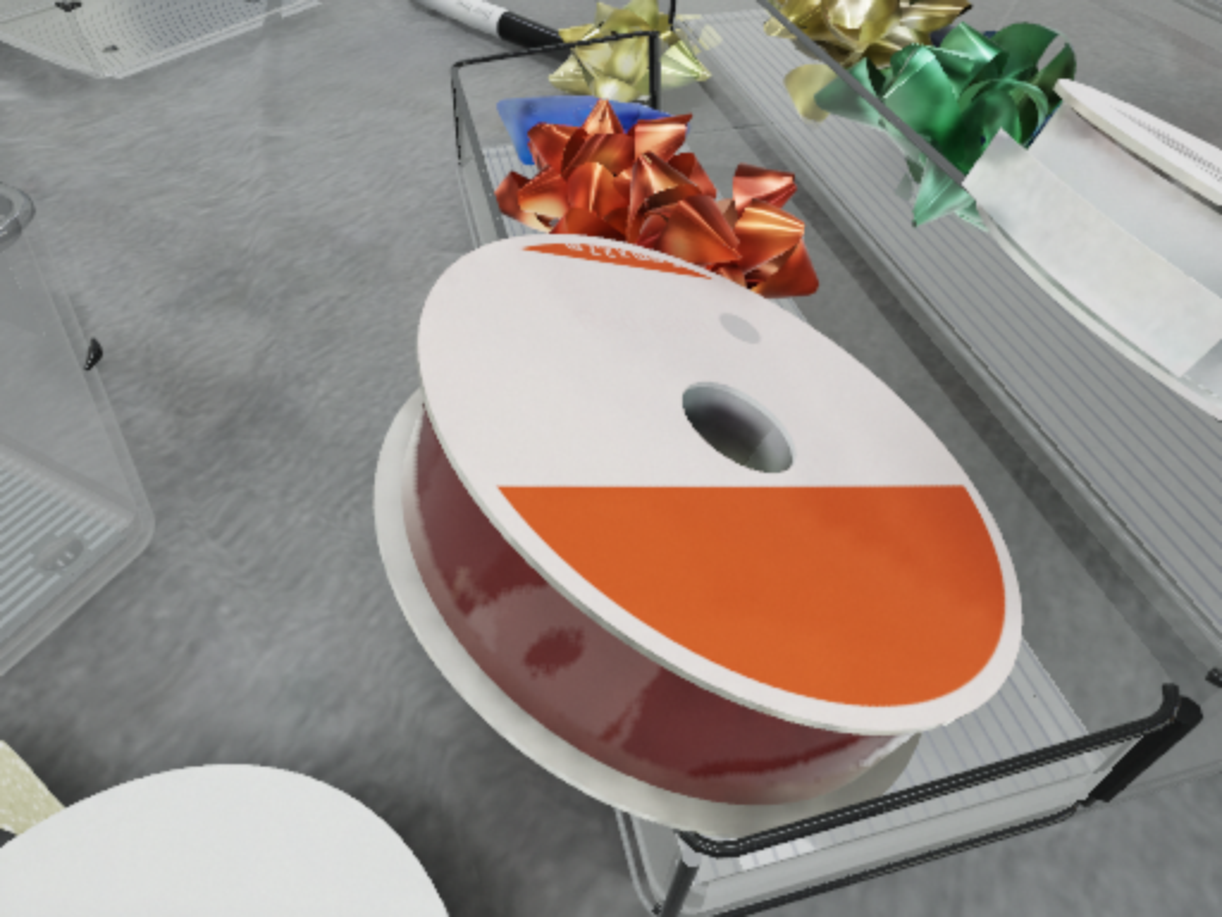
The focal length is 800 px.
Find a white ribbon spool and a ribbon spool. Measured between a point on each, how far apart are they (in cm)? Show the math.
White ribbon spool: pixel (1111, 244), depth ≈ 9.9 cm
Ribbon spool: pixel (576, 543), depth ≈ 8.8 cm
Offset across the image ≈ 7.5 cm
Depth offset = 9.9 - 8.8 = 1.1 cm
Distance = √(offset across the image² + depth offset²) = √(7.5² + 1.1²) = 7.6 cm
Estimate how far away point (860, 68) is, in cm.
17.7
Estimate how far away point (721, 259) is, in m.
0.157
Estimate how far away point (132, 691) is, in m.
0.149
